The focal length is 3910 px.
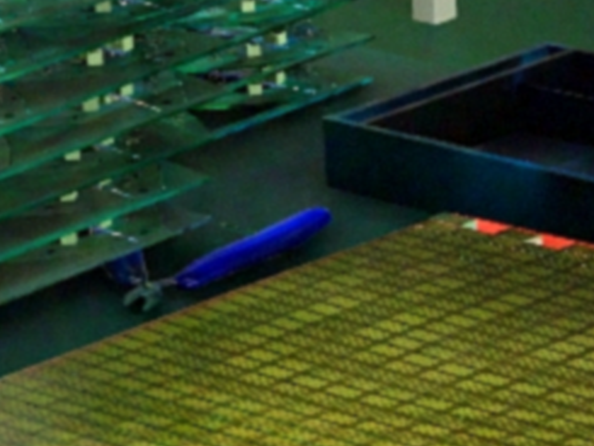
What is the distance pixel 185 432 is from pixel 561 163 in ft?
1.359

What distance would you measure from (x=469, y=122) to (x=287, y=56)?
5.13 inches

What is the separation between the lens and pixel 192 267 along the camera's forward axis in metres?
1.704

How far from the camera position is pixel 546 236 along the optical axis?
167.8cm

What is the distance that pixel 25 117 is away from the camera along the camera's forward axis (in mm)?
1646

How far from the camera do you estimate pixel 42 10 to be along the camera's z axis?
164.0 centimetres

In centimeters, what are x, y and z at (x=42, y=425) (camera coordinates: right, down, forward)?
(-9.7, 7.7, 148.6)

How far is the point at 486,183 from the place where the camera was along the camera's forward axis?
1.753 metres

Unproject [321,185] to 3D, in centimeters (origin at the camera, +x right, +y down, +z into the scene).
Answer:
(1.1, -1.8, 183.6)

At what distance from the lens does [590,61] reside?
1898 millimetres

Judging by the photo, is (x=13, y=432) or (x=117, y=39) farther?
(x=117, y=39)

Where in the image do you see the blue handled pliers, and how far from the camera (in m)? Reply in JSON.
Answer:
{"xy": [243, 250], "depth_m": 1.720}

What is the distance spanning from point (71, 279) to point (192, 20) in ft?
0.847

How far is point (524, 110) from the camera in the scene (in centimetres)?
187.8

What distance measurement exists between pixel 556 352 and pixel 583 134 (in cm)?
34.6

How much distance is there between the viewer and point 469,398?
4.859ft

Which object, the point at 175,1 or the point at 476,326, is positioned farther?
the point at 175,1
